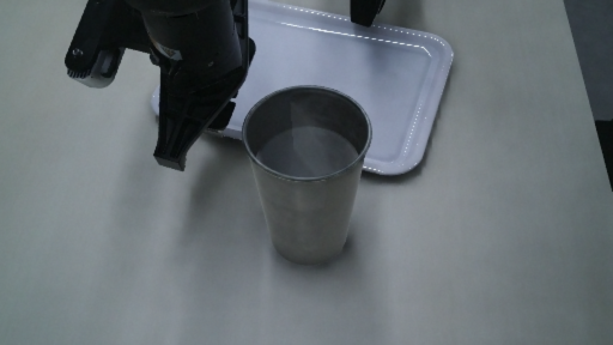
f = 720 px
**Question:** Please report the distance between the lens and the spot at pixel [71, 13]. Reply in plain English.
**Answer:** In this image, the depth of the spot at pixel [71, 13] is roughly 0.775m.

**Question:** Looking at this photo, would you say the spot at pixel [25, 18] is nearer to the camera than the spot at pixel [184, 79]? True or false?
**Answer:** False

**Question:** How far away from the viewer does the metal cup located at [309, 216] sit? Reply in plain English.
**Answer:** The metal cup located at [309, 216] is at a depth of 0.503m.

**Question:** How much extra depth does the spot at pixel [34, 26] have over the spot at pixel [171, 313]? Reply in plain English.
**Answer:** Behind the spot at pixel [171, 313], at a greater camera distance, sits the spot at pixel [34, 26], by 0.219m.

